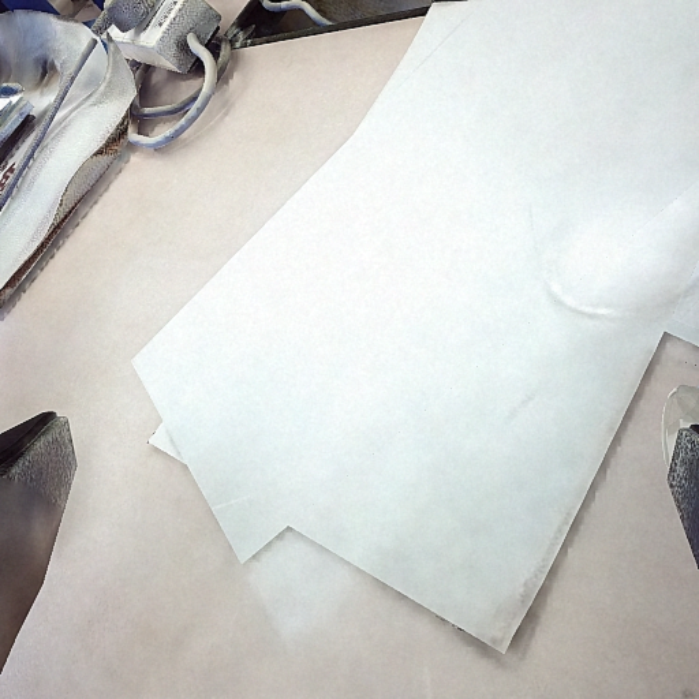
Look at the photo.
1. Is it pixel (609, 526) or pixel (406, 48) that's closer to the camera? Reply in plain English.
Should be pixel (609, 526).
2. Could you figure out which of pixel (455, 93) and pixel (676, 352) is farther away? Reply in plain English.
Pixel (455, 93), by depth.
3. Pixel (129, 385): how much farther than pixel (612, 249) in meters? Reply in plain English.
Estimated 0.138m.
